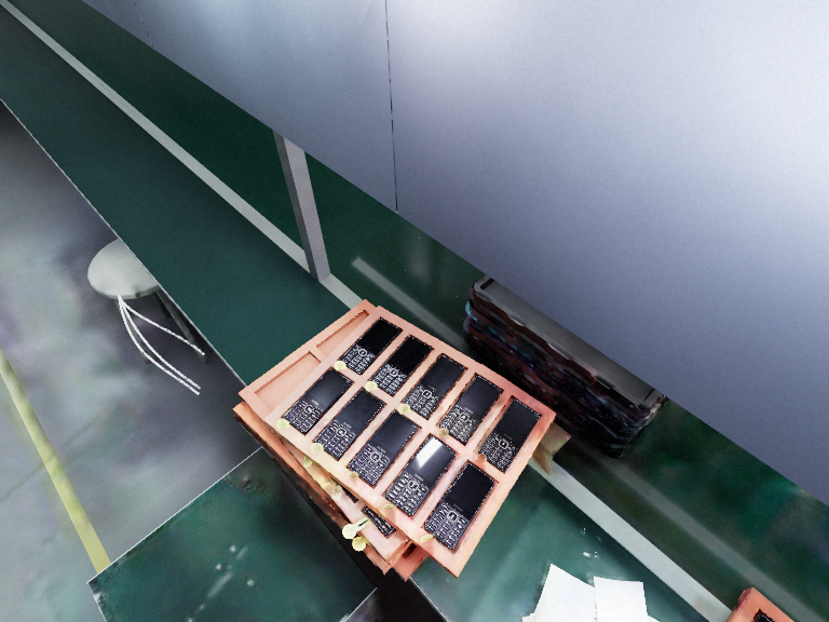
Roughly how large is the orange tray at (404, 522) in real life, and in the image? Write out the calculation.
Physical size ≈ 40.9 cm
Edges: (329, 354), (506, 496)
Size in pixels = √((506 − 329)² + (496 − 354)²) = 227 px
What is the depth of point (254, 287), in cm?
122.0
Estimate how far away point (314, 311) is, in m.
1.169
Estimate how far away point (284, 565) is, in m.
1.100
